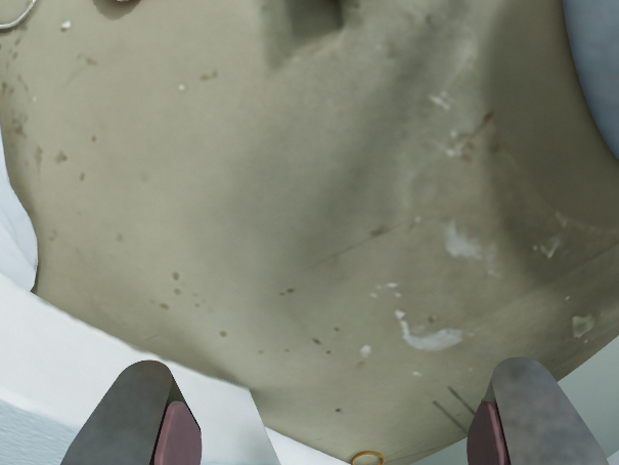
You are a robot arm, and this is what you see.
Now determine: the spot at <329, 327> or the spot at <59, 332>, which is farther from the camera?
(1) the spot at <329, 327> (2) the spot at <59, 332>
(1) the spot at <329, 327>
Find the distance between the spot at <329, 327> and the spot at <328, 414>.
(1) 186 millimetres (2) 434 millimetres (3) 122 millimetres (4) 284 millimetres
(3) 122 millimetres
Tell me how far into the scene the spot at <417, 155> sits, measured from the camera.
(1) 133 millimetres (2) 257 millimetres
(2) 257 millimetres
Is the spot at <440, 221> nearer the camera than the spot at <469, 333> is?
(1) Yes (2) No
(1) Yes
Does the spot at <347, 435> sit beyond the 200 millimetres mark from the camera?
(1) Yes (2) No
(1) Yes
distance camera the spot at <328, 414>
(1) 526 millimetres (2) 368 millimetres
(2) 368 millimetres
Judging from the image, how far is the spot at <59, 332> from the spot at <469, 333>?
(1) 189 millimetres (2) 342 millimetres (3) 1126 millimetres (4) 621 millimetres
(2) 342 millimetres
